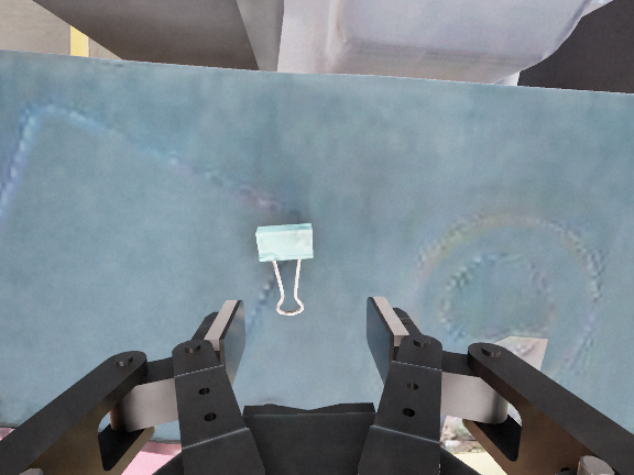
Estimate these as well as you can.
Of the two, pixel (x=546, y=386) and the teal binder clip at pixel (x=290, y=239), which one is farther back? teal binder clip at pixel (x=290, y=239)
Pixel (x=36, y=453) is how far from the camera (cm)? 6.7
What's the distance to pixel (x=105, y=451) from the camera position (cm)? 9.2
